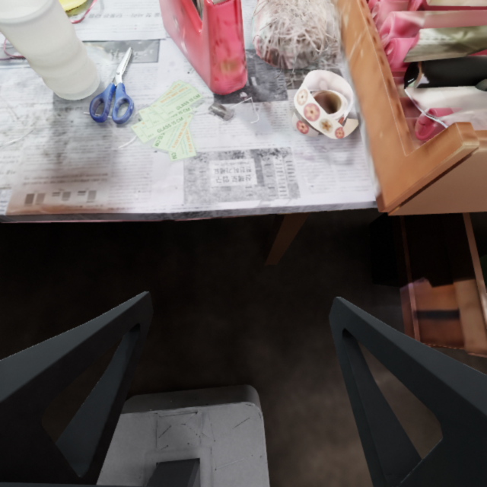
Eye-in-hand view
- To aim at the sticker roll seen at (327,87), where should the TCP go, across and up or down, in cm?
- Roughly 12.6 cm right and 12.4 cm up.
- In this image, how far are the gripper's fingertips from the red tape dispenser seen at (199,39), in cm?
- It measures 37.5 cm.
- How far left/right must the TCP travel to sit in line with the black cylinder seen at (467,65), in cm?
- Probably 27.2 cm right.
- Relative to the gripper, how far over to the left or right is the spot at pixel (307,109), in cm?
- It's 8.2 cm right.
- How much do I need to move up or down, in my own frame, to center the gripper on the black cylinder seen at (467,65), in cm?
- 14.0 cm up in the wrist view.
- Find the gripper displacement, left-right and up-down in the camera view, that aligns it with the brown crate seen at (404,189). [cm]
- I'd say 17.0 cm right and 1.7 cm up.
- Along the approach axis, how far is the brown crate seen at (404,189) ahead of the jaws, in cm?
- The brown crate seen at (404,189) is 15.6 cm ahead.
